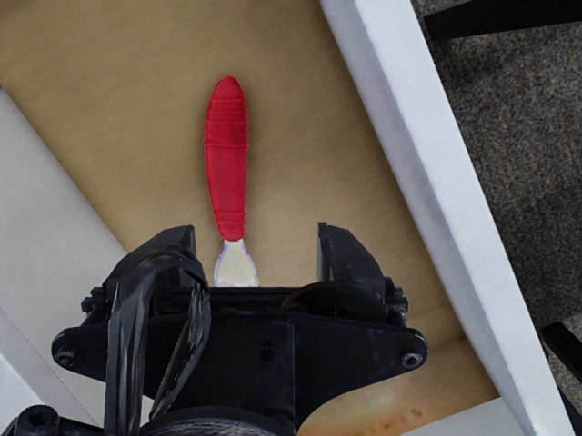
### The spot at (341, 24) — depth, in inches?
Maybe 6.4 inches.

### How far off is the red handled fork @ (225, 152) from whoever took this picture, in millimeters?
I'd say 211 millimeters.

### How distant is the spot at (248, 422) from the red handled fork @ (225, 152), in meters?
~0.154 meters

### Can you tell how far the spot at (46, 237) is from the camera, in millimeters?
190 millimeters, roughly.

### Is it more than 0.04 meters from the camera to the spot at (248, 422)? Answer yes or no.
yes

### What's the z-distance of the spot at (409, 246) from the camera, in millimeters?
246 millimeters from the camera.

